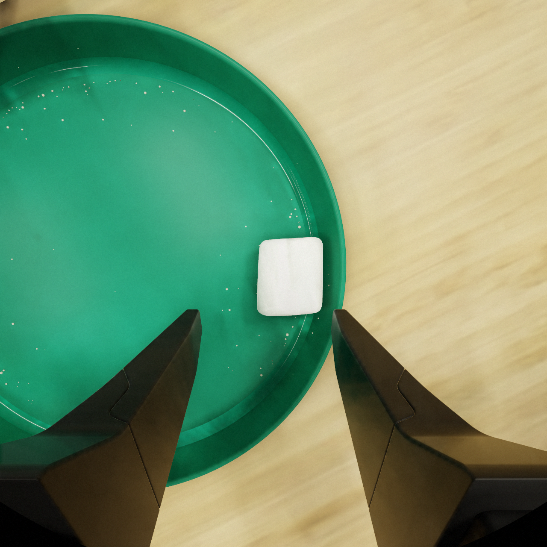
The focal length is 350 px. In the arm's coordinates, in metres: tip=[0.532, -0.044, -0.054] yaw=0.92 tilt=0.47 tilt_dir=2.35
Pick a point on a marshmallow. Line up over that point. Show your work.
Marshmallow: pixel (280, 286)
Where the gripper would land: (264, 312)
Gap right in the image ≈ 0.007 m
Gap up in the image ≈ 0.011 m
Image right, in the arm's axes = (cos(yaw), sin(yaw)) = (cos(0.92), sin(0.92)) = (0.606, 0.796)
Image up, in the arm's axes = (-sin(yaw), cos(yaw)) = (-0.796, 0.606)
Move = gap right × image right + gap up × image up = 0.007 × (0.606, 0.796) + 0.011 × (-0.796, 0.606) = (-0.005, 0.012) m
Target = tip + move = (0.532, -0.044) + (-0.005, 0.012) = (0.527, -0.032) m
Distance to move = √((-0.005)² + 0.012²) = 0.013 m
Lined up already (within 0.02 m)? 0.013 < 0.02, so yes
